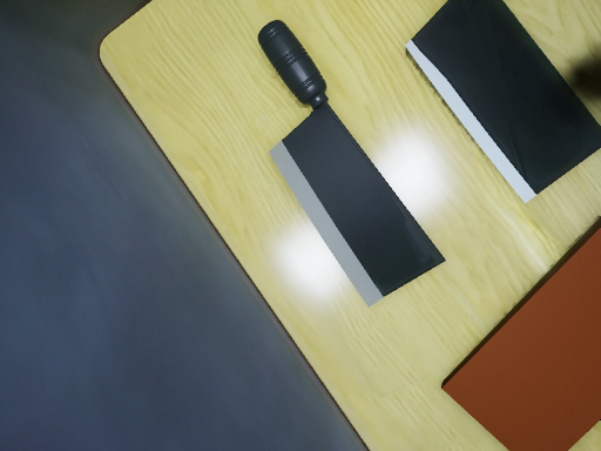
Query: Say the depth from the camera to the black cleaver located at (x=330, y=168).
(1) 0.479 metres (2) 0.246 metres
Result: (1) 0.479 metres
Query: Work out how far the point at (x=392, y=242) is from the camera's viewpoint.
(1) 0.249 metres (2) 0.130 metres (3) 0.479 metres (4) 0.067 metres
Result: (3) 0.479 metres
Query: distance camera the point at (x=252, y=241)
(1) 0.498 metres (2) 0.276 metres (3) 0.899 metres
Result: (1) 0.498 metres
